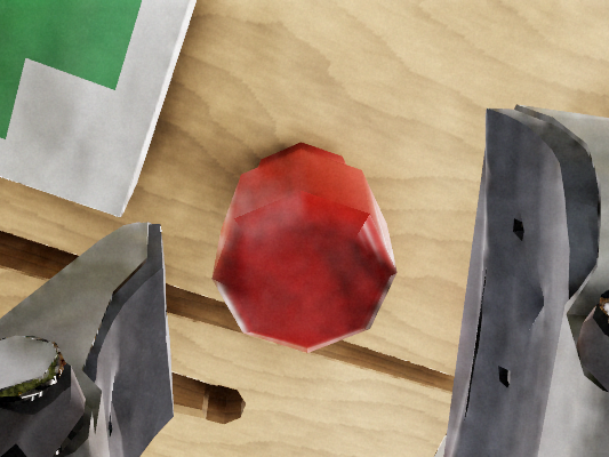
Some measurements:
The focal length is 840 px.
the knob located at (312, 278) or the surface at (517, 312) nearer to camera surface at (517, 312)
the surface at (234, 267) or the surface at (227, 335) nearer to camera surface at (234, 267)
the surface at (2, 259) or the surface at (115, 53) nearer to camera surface at (115, 53)
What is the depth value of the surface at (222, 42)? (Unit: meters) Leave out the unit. 0.125
